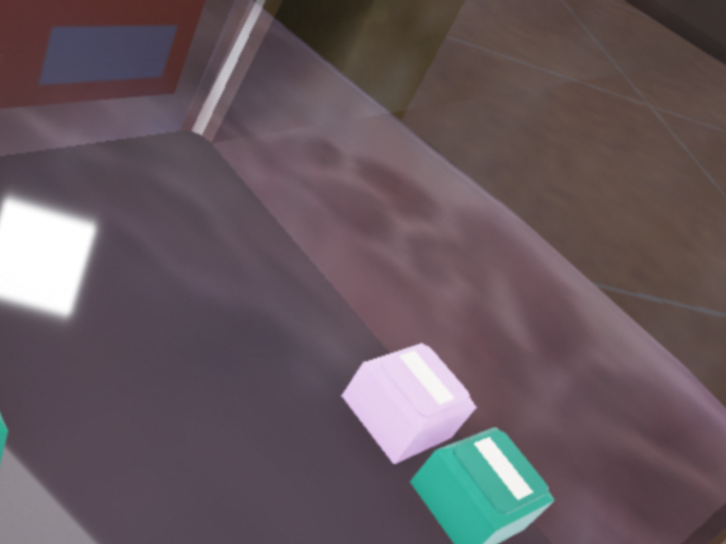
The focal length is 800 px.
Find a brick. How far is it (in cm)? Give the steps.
Pixel: (483, 468)
Edges: (450, 444), (514, 534)
Span in pixels = √((514 - 450)² + (534 - 444)²) = 110 px
Physical span ≈ 1.9 cm
Depth = focal length × physical span / span in pixels = 800 × 1.9 / 110 = 13.8 cm
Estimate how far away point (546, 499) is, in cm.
13.4
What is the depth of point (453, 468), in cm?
13.1
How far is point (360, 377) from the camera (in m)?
0.142
